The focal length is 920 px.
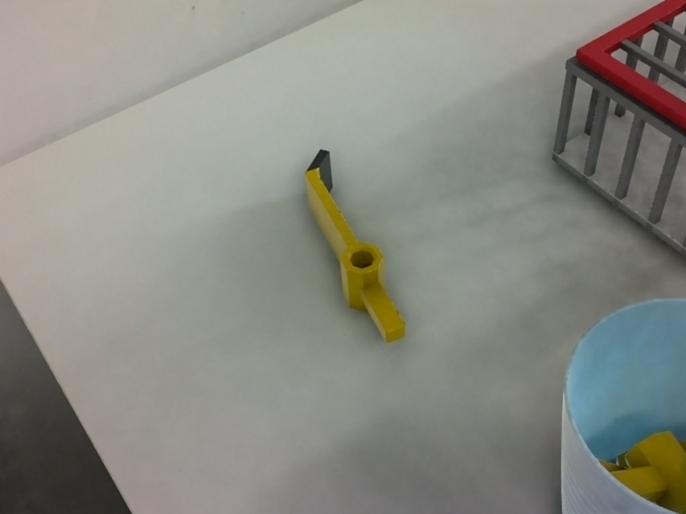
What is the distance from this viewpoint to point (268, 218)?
43.9 cm

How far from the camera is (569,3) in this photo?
21.14 inches

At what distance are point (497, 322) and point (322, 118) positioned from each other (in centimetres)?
15.6

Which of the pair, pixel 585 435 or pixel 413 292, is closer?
pixel 585 435

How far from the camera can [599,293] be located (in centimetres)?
39.9

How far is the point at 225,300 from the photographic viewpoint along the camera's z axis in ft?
1.338

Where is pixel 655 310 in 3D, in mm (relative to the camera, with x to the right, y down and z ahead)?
(99, 17, 294)

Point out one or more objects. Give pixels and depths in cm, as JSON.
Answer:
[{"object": "grey wire basket", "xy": [644, 156], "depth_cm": 44.0}]

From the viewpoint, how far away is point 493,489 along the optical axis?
1.125 feet

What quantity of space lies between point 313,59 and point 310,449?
0.803 ft

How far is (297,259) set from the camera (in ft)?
1.381

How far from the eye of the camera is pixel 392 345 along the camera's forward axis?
387 millimetres

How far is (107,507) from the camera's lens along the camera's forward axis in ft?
2.427

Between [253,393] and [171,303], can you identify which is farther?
[171,303]

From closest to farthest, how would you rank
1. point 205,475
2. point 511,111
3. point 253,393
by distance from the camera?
point 205,475, point 253,393, point 511,111

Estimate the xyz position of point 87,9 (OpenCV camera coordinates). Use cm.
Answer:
(-12.6, -12.3, 45.0)

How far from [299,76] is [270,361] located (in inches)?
7.43

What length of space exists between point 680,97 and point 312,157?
7.38 inches
